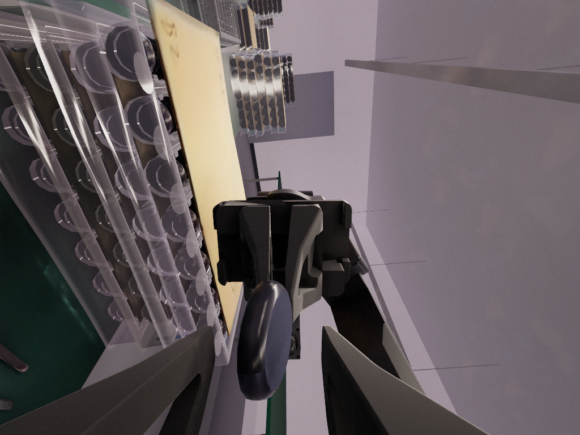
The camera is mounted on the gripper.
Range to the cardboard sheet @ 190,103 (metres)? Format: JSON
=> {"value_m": 0.303}
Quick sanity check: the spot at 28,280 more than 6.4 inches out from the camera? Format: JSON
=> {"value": true}
